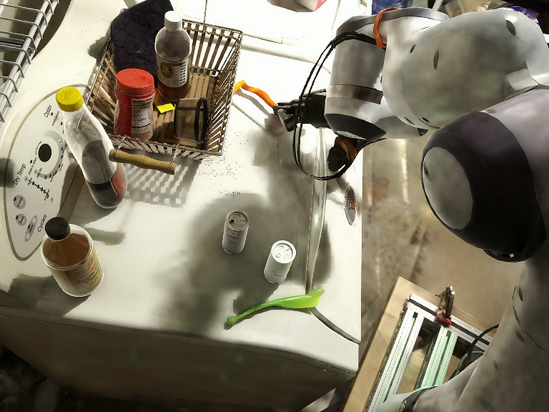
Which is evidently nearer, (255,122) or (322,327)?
(322,327)

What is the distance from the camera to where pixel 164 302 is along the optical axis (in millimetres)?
801

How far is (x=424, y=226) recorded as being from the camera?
206.2cm

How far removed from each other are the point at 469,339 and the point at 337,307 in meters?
0.296

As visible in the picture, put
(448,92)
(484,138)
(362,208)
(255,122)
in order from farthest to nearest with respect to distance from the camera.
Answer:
(362,208) → (255,122) → (448,92) → (484,138)

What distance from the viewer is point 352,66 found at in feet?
2.338

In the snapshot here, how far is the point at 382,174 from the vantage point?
2165 mm

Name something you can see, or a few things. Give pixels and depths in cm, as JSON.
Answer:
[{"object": "brown basket", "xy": [202, 84], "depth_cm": 104.7}, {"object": "clear bottle", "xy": [96, 166], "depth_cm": 76.7}, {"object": "orange utensil", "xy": [265, 99], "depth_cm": 102.4}, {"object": "jar", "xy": [141, 122], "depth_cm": 88.5}, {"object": "apple cider bottle", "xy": [70, 255], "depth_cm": 66.6}]

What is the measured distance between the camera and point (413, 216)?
2079 millimetres

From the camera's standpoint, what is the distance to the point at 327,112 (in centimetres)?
74.5

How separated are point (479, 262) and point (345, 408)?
1.341m

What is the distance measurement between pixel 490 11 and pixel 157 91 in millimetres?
736

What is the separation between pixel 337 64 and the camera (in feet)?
2.403

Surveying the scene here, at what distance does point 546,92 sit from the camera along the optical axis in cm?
37.5

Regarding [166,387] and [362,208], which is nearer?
[166,387]

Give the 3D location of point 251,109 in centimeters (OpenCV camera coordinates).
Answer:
(-5.0, -20.8, 103.4)

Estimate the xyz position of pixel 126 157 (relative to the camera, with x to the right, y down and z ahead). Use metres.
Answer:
(-0.239, -0.078, 0.775)

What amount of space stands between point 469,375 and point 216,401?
2.899 ft
